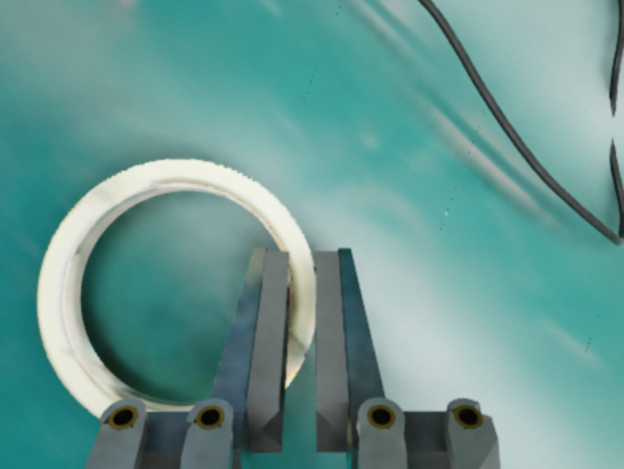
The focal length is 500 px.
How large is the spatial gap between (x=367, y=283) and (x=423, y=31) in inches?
4.09

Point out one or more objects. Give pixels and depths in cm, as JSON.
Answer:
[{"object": "black cables", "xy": [612, 159], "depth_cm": 19.8}]

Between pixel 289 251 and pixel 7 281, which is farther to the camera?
pixel 7 281

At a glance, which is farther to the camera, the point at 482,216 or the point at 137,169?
the point at 482,216

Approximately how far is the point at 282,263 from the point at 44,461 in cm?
12.6

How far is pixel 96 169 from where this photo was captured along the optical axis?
20.0 centimetres

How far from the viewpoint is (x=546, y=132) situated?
200 millimetres

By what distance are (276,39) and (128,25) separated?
0.060 m

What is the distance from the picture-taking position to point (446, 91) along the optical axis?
0.659 feet

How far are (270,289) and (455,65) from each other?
0.121 m

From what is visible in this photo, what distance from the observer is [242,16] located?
203 millimetres

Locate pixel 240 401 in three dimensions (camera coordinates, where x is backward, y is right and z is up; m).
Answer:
(-0.116, -0.017, -0.038)

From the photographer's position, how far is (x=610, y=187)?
0.652 ft

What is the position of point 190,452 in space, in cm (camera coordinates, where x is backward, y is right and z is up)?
(-10.0, -2.4, -4.3)

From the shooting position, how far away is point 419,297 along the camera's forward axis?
0.647ft

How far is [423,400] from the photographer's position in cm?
19.6

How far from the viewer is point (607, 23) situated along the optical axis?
202 mm

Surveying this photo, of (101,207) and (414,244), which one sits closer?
(101,207)
